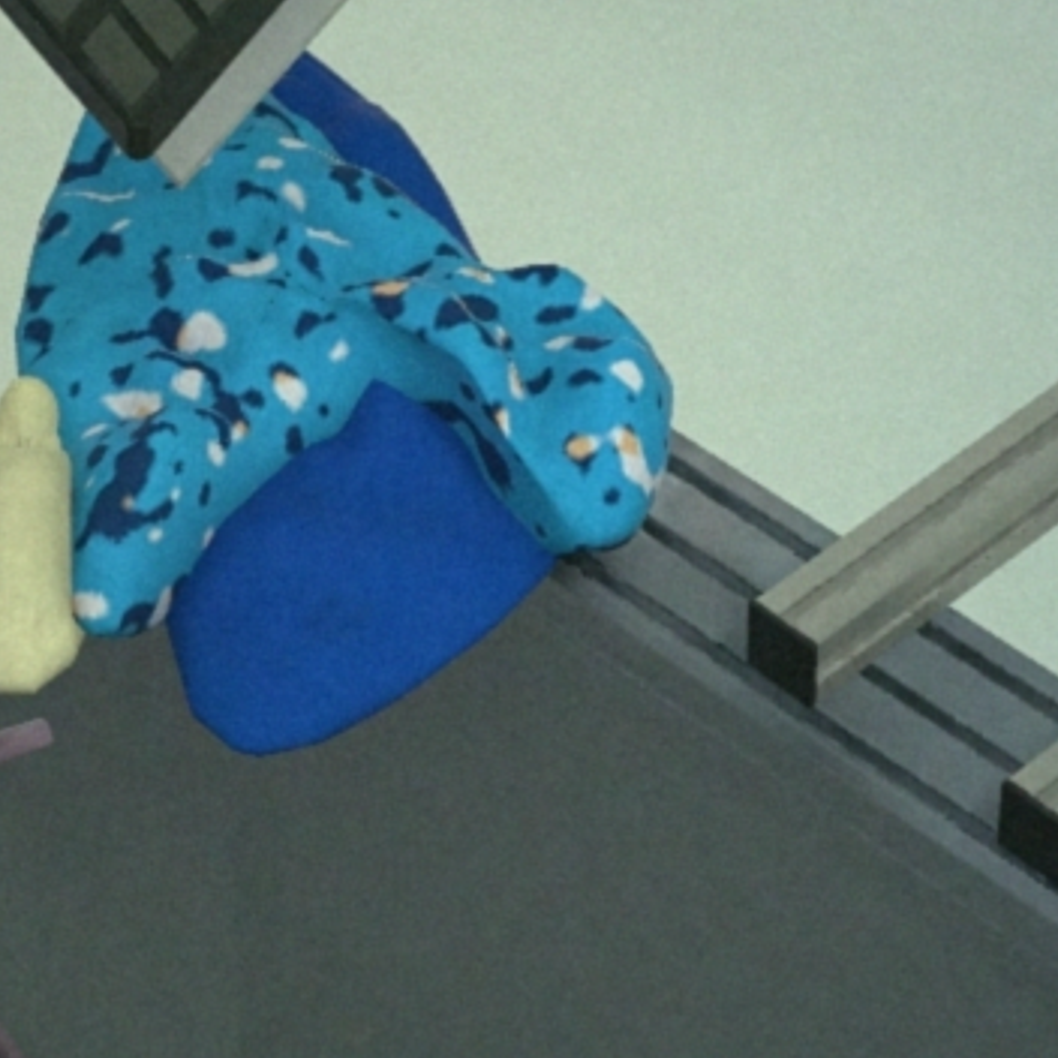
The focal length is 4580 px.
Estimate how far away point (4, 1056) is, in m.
1.271
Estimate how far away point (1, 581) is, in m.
1.530
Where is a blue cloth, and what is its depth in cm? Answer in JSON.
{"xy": [350, 617], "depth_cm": 154.4}
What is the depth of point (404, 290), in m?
1.585
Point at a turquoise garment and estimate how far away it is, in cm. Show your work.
Pixel: (208, 386)
Opposite edges: (48, 385), (591, 288)
Size in pixels = sqrt((591 - 48)^2 + (385 - 288)^2) = 552 px
Actual size ≈ 19.5 cm
Depth = focal length * actual size / size in pixels = 4580 * 19.5 / 552 = 161.8 cm
